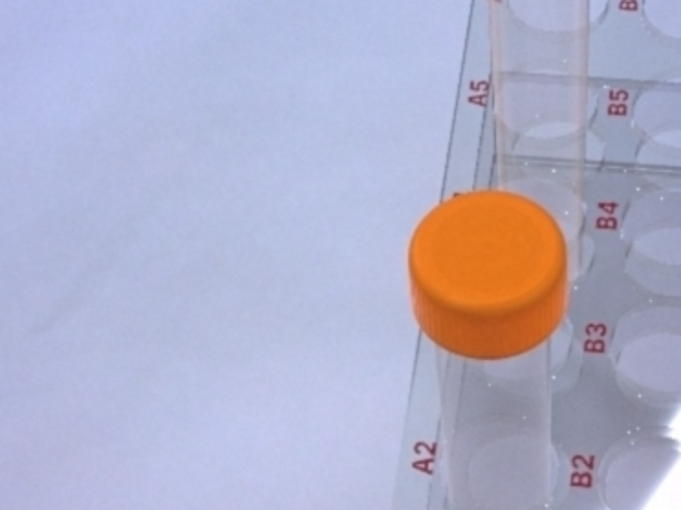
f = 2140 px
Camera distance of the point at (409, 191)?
443 mm
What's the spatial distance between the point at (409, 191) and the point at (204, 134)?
47 mm
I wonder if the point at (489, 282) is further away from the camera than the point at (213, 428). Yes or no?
no
